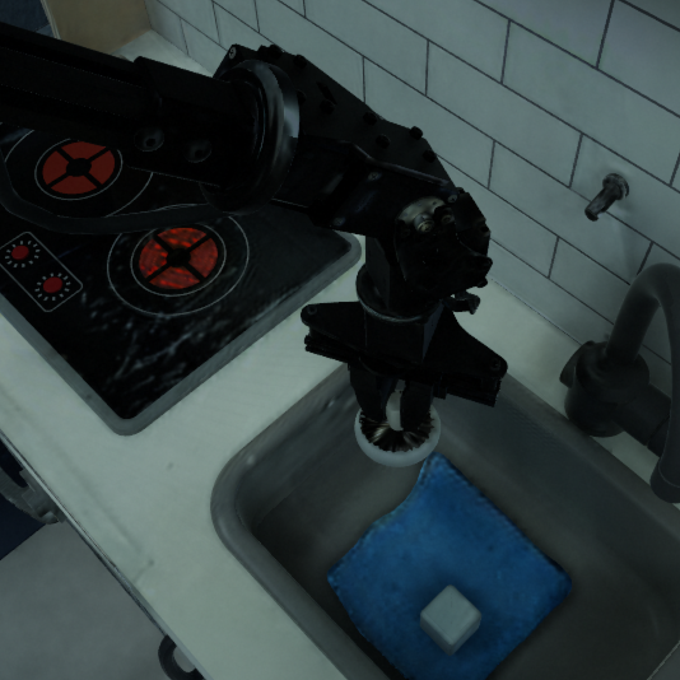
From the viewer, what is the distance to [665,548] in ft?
1.581

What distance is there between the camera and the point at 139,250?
59.0cm

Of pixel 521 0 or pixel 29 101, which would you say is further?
pixel 521 0

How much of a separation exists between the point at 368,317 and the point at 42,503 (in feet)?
0.856

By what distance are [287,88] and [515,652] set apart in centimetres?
35.7

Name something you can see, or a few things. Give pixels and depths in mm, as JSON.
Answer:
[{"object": "cube", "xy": [448, 632], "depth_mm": 484}, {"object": "blue cloth", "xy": [437, 518], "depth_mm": 546}]

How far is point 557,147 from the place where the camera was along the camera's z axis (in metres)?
0.449

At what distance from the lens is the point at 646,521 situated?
0.482 meters

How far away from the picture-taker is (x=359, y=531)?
0.550 m

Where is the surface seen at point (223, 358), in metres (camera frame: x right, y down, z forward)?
(-0.069, 0.011, 0.541)

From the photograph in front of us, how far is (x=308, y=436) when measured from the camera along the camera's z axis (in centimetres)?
53.4

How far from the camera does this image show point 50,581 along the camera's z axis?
102.4 centimetres

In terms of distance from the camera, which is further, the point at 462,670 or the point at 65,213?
the point at 65,213

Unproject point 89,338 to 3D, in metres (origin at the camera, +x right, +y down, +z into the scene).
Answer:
(-0.152, -0.001, 0.553)

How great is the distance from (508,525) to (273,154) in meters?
0.334

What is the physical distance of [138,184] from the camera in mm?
623

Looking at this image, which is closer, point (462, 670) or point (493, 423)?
point (462, 670)
